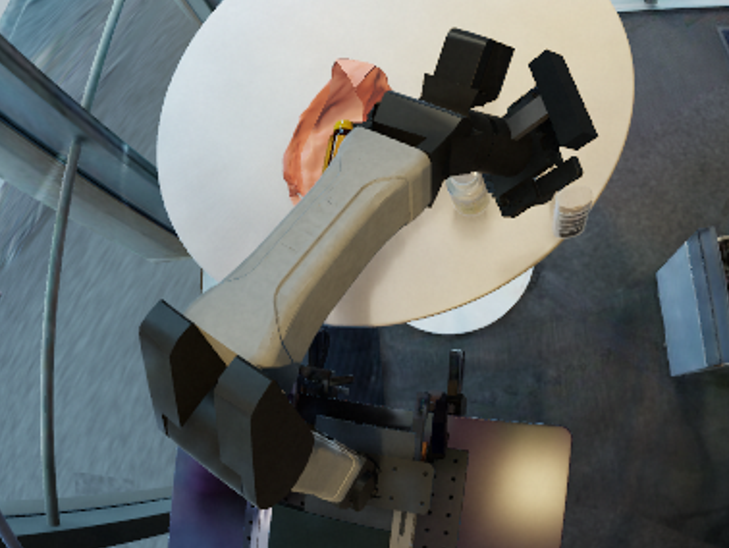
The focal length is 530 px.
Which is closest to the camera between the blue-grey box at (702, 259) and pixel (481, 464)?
Pixel (481, 464).
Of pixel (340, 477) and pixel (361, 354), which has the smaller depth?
Pixel (340, 477).
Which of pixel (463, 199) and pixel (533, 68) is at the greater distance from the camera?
Pixel (463, 199).
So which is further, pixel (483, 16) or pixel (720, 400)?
Pixel (720, 400).
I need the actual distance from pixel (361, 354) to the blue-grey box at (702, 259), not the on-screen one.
~114.5 centimeters.
